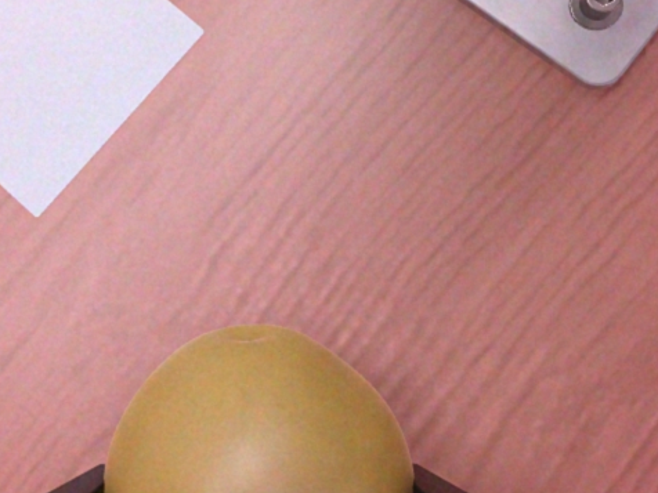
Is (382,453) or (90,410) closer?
(382,453)

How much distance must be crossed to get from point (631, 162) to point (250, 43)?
0.116 metres

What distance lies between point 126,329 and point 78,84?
0.250 ft

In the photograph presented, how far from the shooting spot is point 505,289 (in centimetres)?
23.6

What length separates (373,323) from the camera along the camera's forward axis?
235 mm

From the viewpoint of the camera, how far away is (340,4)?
0.246 m

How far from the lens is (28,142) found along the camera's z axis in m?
0.242

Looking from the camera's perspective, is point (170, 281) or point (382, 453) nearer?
point (382, 453)

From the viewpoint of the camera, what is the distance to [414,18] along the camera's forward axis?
246 millimetres

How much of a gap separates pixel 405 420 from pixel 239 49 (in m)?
0.120

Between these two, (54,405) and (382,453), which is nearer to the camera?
(382,453)

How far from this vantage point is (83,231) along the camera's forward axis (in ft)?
0.783

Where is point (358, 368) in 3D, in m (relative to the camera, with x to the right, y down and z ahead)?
(0.008, 0.035, 0.234)

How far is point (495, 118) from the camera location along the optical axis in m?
0.242

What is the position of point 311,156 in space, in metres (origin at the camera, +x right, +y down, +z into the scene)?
(-0.005, -0.027, 0.241)

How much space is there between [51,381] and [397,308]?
0.103 meters

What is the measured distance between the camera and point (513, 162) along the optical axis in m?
0.240

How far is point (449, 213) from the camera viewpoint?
23.9 cm

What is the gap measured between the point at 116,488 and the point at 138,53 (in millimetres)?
143

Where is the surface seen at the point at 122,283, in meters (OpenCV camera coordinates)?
(-0.061, 0.011, 0.237)

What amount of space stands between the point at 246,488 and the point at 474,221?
125 millimetres
